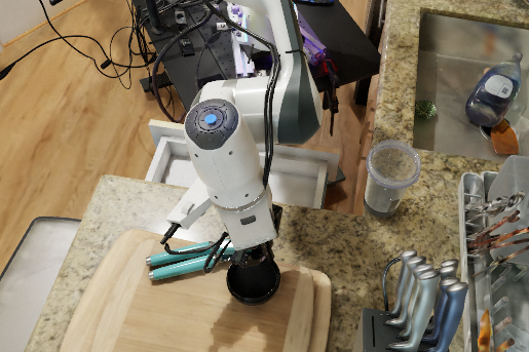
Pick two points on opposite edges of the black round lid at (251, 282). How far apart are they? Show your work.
True span ≈ 9.3 cm
Endpoints: (227, 286), (280, 279)
Apparent span = sqrt((280 - 227)^2 + (286 - 279)^2) = 53 px
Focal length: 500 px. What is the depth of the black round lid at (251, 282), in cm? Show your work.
Distance from the camera = focal length * true span / apparent span = 500 * 9.3 / 53 = 87.7 cm
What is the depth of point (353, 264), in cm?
100.0
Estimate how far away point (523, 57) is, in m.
1.53
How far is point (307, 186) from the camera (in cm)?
123.6
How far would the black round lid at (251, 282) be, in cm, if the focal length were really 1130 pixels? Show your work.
Distance from the camera = focal length * true span / apparent span = 1130 * 9.3 / 53 = 198.3 cm
